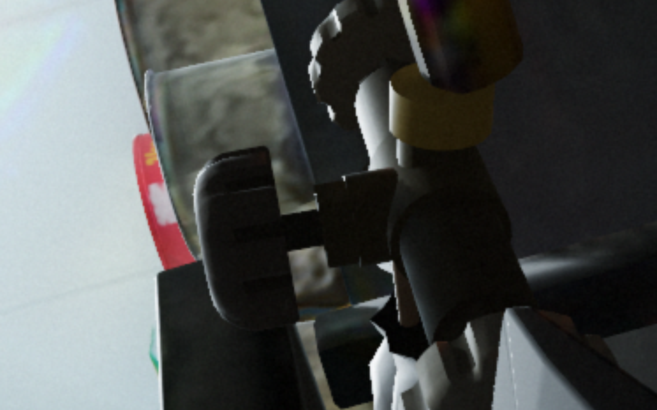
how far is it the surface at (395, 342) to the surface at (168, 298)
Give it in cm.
27.0
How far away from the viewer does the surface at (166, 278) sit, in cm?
49.5
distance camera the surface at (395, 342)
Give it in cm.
22.1
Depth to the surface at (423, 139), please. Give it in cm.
20.3
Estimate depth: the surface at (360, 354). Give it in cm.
47.7
